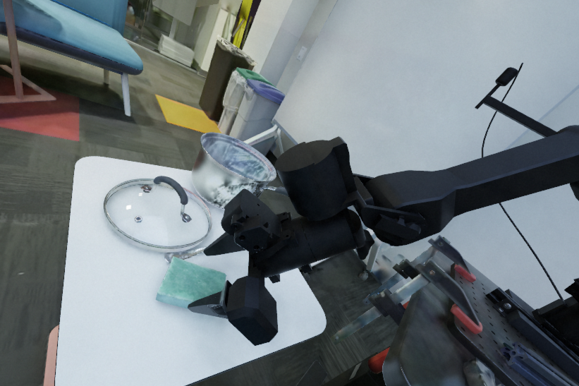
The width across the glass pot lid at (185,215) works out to 160 mm.
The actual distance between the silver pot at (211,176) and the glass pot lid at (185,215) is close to 101 mm.
